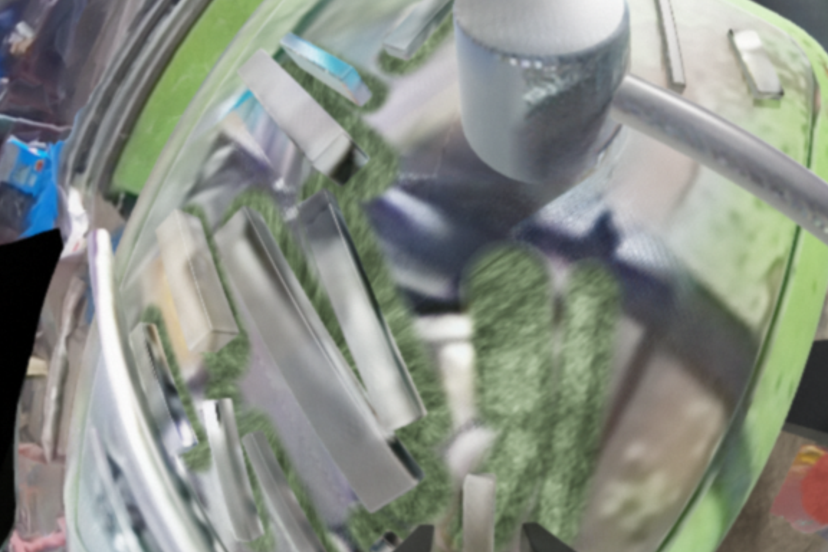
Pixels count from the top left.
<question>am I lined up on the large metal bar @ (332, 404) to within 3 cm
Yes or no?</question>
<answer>No.</answer>
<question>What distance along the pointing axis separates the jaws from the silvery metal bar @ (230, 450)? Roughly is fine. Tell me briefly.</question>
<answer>Around 3 cm to go.</answer>
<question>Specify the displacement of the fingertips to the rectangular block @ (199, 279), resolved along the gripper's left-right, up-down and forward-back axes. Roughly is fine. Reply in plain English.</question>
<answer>10 cm to the left, 7 cm up and 4 cm forward from the fingertips.</answer>
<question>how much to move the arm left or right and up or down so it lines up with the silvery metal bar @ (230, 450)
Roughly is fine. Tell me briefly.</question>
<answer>Just 9 cm to the left and 1 cm up.</answer>
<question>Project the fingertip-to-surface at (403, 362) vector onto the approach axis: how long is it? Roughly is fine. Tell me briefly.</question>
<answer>Roughly 3 cm.</answer>
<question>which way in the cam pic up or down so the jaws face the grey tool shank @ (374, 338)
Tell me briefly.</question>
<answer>Nudge it up.</answer>
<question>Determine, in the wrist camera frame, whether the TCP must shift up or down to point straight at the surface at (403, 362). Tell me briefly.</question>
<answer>Up, in the image.</answer>
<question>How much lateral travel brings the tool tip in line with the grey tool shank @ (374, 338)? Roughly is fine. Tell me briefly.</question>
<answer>It comes to 3 cm to the left.</answer>
